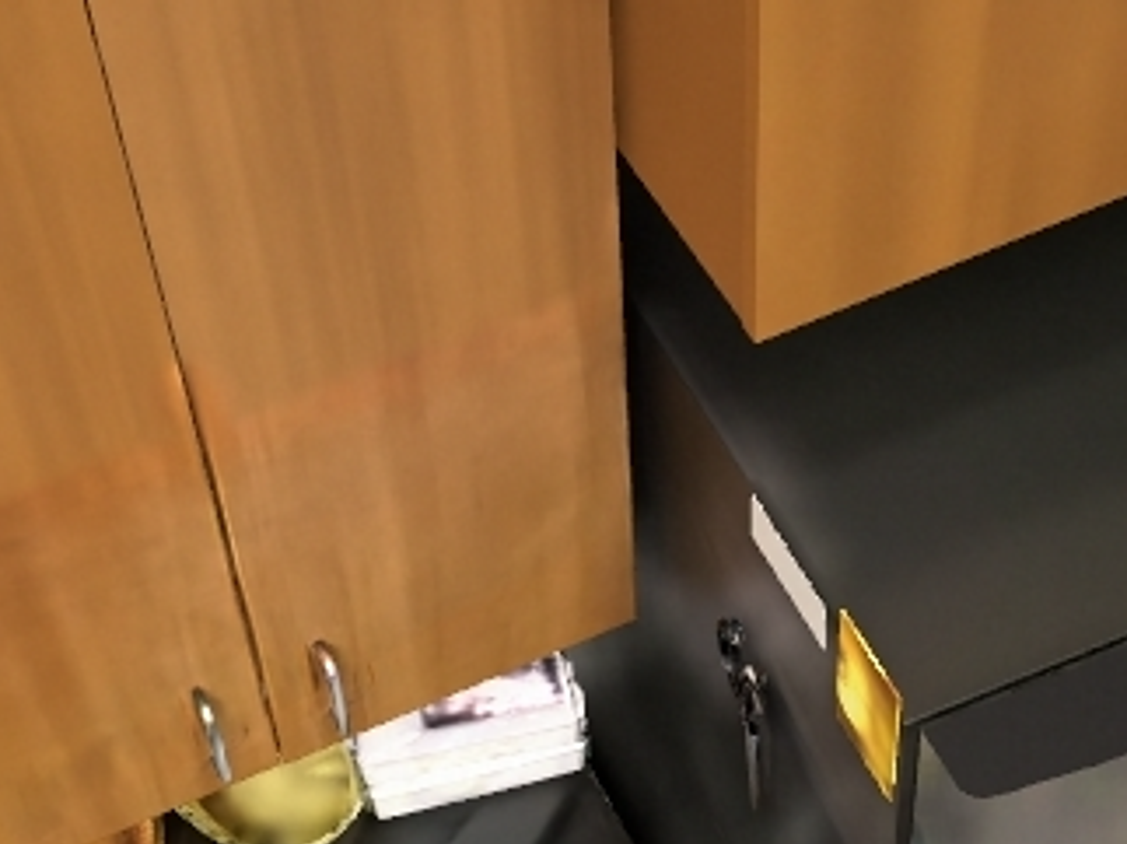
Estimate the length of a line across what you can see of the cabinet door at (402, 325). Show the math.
True size ~ 34.8 cm
Edges: (182, 383), (619, 269)
Apparent size = sqrt((619 - 182)**2 + (383 - 269)**2) = 452 px
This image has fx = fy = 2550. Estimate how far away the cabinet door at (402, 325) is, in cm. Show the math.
Depth = focal length * true size / apparent size = 2550 * 34.8 / 452 = 196.3 cm
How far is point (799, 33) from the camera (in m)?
1.51
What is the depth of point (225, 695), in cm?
211.7
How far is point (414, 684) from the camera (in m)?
2.22
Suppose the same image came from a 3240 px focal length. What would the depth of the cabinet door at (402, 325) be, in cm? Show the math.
Depth = focal length * true size / apparent size = 3240 * 34.8 / 452 = 249.5 cm
